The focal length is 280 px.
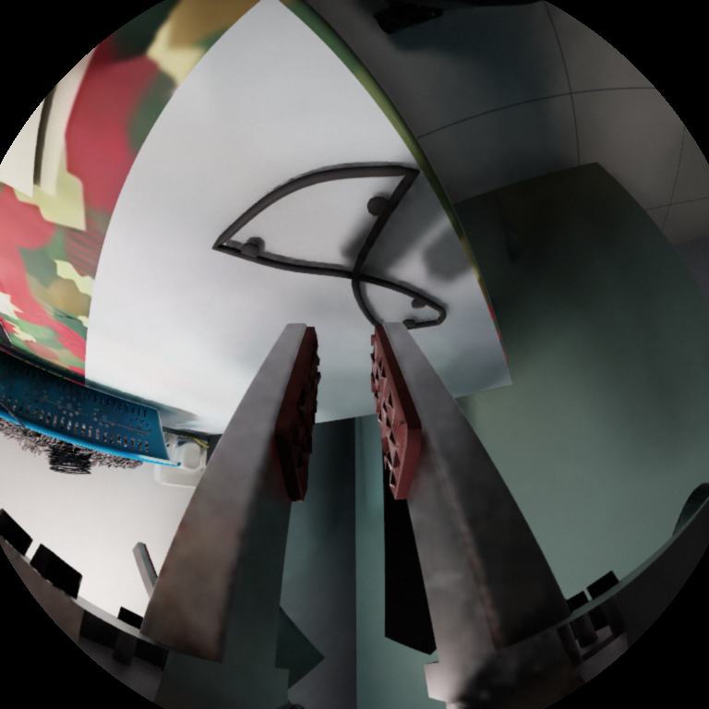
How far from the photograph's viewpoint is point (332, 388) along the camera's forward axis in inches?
7.56

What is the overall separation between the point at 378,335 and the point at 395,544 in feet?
1.614

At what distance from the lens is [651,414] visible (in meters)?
0.312

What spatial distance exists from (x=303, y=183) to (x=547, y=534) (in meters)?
0.623

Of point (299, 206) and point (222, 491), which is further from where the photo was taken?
point (299, 206)

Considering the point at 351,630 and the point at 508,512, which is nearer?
the point at 508,512

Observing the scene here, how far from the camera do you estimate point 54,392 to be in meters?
0.154

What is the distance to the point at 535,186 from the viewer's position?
0.643m

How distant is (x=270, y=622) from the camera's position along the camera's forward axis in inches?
0.77

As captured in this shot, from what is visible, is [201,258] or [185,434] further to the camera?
[185,434]

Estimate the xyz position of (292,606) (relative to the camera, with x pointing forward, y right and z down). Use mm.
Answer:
(468, -153, 620)

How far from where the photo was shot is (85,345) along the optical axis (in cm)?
12.0

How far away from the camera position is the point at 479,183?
0.722m

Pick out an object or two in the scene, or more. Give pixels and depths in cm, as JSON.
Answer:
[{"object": "blue basket", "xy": [155, 440], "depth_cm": 23.7}]

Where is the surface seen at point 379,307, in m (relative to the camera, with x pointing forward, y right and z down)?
(0.104, 0.010, -0.018)

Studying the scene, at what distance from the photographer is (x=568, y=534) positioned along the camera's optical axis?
1.103 ft

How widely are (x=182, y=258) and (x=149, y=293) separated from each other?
29 mm

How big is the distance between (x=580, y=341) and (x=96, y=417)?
80.1 cm
